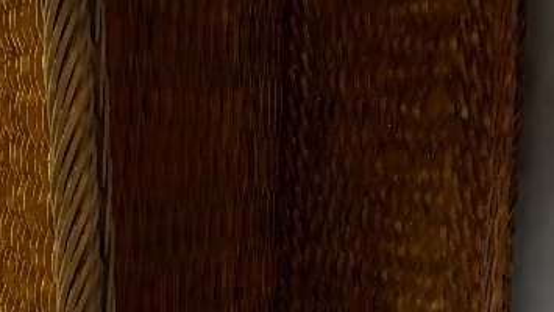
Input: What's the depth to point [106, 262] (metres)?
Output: Approximately 0.215 m.
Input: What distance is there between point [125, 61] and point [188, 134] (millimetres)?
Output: Approximately 37 mm.
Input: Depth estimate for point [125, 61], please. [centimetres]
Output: Approximately 31.2 cm.
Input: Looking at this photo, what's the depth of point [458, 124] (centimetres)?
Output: Approximately 34.1 cm.
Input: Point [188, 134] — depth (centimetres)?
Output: Approximately 33.2 cm.
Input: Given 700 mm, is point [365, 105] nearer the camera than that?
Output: Yes.
